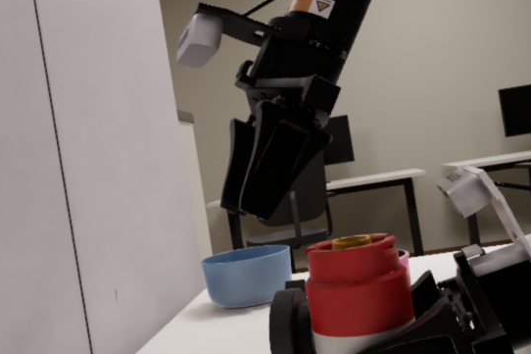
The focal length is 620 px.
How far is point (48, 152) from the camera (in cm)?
51.9
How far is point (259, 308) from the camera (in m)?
0.718
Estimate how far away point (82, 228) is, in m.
0.560
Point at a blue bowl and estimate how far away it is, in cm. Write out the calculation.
Pixel: (230, 272)
Edges: (205, 284), (290, 270)
Span in the image = √((290 - 205)² + (284 - 270)²) = 86 px
True span ≈ 10.4 cm
Depth = focal length × true span / span in the image = 620 × 10.4 / 86 = 75.0 cm
